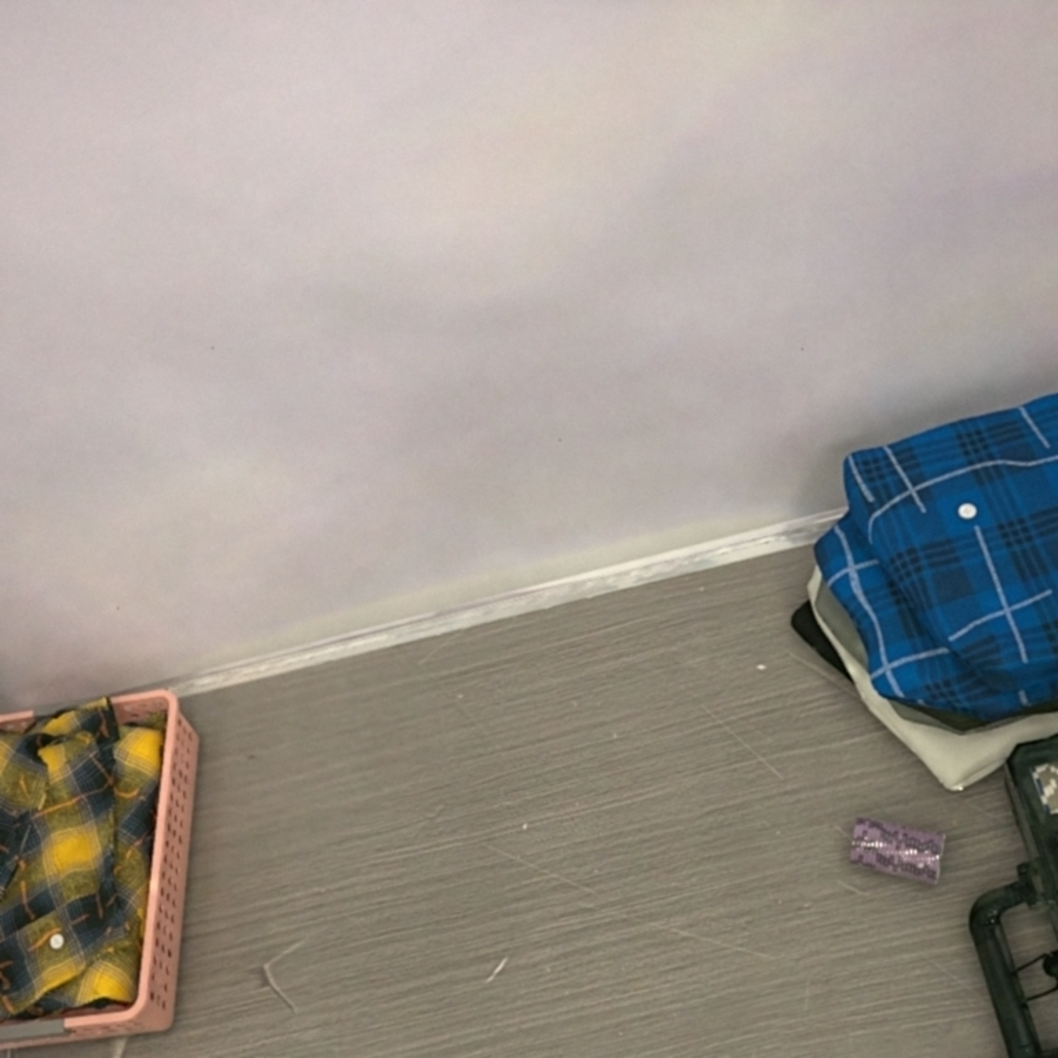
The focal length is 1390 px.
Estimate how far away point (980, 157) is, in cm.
99.0
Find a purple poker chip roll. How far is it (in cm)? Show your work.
Pixel: (901, 856)
Edge pixels: (852, 840), (940, 859)
Apparent size = √((940 − 852)² + (859 − 840)²) = 90 px
Real size ≈ 6.7 cm
Depth = focal length × real size ÷ apparent size = 1390 × 6.7 ÷ 90 = 103.5 cm
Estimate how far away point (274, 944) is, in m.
1.194
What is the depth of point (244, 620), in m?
1.326
